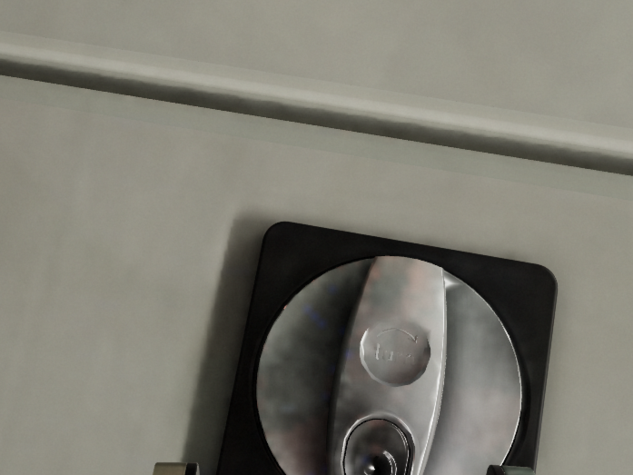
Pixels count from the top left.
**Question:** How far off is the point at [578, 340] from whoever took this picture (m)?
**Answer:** 0.266

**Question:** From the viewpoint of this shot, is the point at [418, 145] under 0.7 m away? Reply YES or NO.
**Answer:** YES.

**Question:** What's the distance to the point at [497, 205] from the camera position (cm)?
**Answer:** 27.6

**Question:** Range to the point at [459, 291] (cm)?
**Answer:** 26.6

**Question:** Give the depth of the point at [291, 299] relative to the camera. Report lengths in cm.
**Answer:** 27.0

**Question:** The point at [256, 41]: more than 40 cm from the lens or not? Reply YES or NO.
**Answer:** NO.

